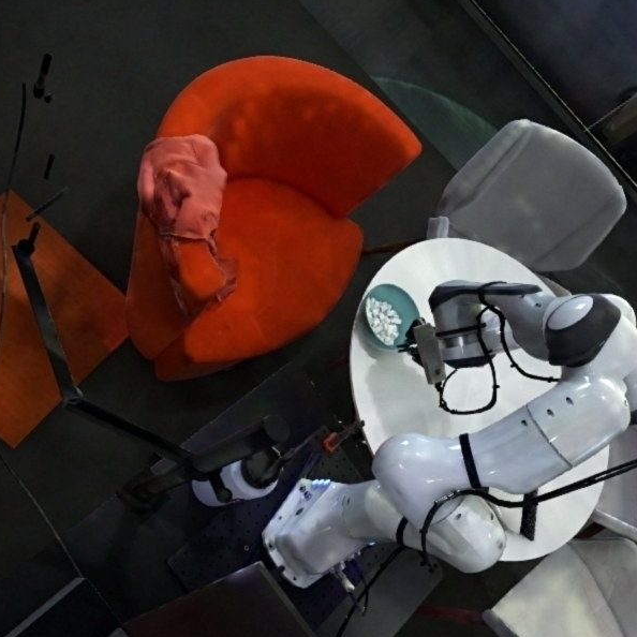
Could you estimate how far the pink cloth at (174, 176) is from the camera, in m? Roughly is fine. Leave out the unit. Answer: 1.4
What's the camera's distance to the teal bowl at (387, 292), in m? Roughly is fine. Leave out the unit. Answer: 1.7
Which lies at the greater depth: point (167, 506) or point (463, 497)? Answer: point (167, 506)
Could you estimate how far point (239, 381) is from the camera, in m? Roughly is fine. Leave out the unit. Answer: 2.3
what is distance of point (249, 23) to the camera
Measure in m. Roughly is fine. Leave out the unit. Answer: 2.9
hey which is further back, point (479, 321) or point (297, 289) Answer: point (297, 289)
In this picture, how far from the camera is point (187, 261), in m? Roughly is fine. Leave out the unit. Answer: 1.5
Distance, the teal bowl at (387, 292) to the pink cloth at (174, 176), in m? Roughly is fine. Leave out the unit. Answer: 0.6
